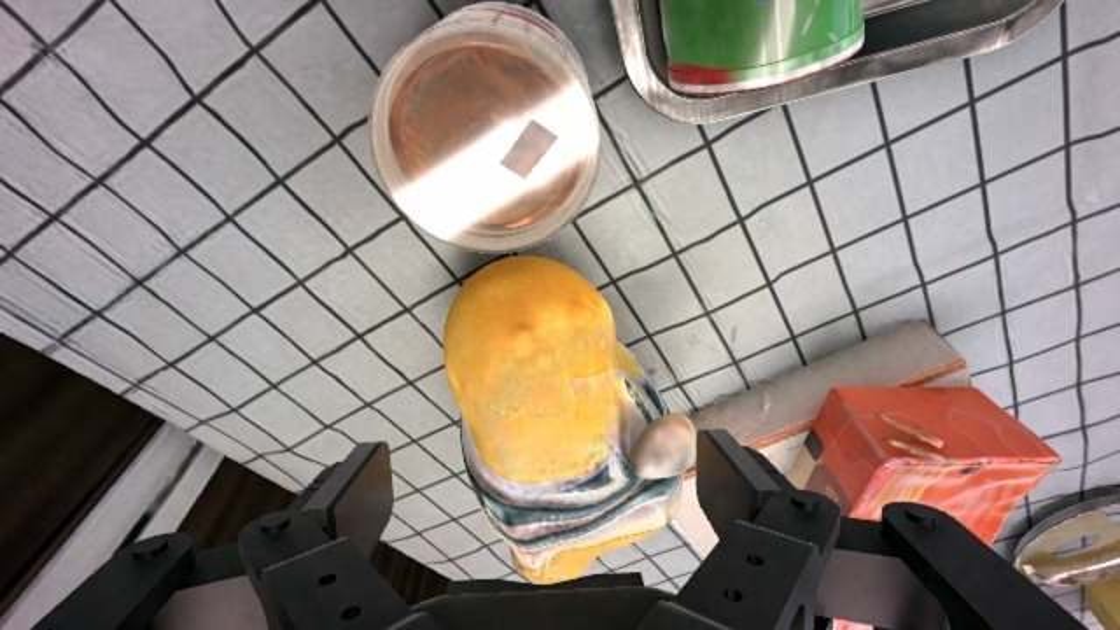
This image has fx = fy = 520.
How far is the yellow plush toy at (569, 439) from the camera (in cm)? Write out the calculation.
True span ≈ 15.0 cm
Edge pixels: (470, 278), (632, 542)
Apparent span = √((632 − 470)² + (542 − 278)²) = 310 px
Depth = focal length × true span / apparent span = 520 × 15.0 / 310 = 25.2 cm
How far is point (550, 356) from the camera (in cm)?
22.4
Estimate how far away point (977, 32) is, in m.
0.209
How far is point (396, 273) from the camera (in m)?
0.294
